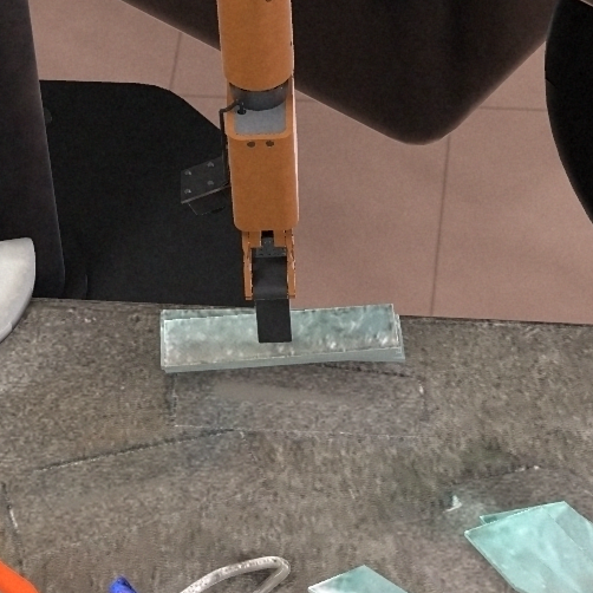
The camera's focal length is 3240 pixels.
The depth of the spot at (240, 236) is 2.7 m.
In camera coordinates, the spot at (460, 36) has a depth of 2.9 m.
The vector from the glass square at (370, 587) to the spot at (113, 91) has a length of 0.9 m.
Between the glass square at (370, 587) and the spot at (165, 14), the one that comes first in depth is the glass square at (370, 587).
